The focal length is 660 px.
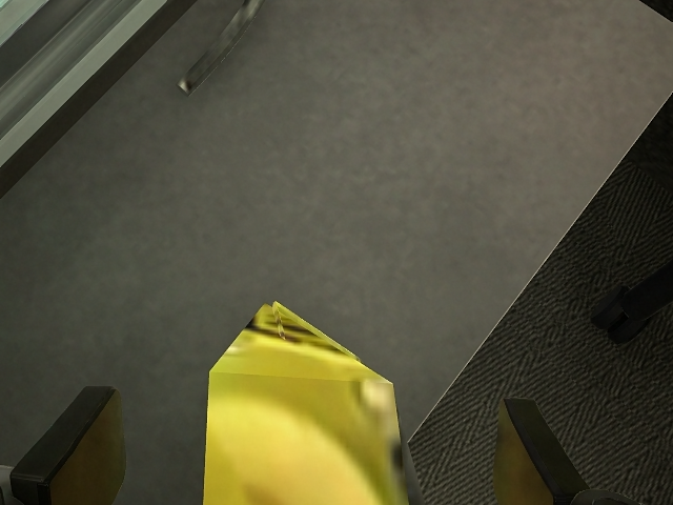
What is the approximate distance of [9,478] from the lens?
10.9cm

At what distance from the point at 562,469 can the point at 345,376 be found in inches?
1.90

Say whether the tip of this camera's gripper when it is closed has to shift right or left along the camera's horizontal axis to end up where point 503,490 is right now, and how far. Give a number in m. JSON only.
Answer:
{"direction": "right", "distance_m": 0.039}

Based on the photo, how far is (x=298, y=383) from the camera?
0.460 feet

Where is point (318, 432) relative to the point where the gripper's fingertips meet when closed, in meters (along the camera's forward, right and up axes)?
(-0.015, 0.002, -0.003)

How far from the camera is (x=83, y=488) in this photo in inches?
4.83

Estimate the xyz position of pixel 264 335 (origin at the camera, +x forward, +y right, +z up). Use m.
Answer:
(0.159, -0.017, -0.020)

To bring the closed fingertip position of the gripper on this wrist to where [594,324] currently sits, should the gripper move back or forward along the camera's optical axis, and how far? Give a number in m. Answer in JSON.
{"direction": "forward", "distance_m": 0.871}

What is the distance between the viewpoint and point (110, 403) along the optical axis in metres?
0.136

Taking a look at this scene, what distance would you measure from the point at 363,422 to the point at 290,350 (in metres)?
0.025

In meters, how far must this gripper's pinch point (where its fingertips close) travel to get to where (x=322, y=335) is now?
0.023

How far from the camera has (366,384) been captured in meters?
0.140

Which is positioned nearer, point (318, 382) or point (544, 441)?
point (544, 441)

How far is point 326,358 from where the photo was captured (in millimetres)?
150

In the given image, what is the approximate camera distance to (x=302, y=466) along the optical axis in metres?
0.137

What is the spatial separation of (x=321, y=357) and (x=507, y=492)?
1.89 inches

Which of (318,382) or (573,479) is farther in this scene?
(318,382)

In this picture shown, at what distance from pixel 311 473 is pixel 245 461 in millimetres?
14

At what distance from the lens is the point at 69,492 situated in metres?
0.116

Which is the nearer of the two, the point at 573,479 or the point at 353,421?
the point at 573,479

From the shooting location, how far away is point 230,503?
135mm

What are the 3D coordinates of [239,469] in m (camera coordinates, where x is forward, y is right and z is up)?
(0.137, -0.020, -0.045)

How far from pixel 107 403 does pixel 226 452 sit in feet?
0.085

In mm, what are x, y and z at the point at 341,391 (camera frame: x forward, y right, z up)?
(140, 1, -29)

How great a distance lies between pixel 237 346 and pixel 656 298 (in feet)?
3.005
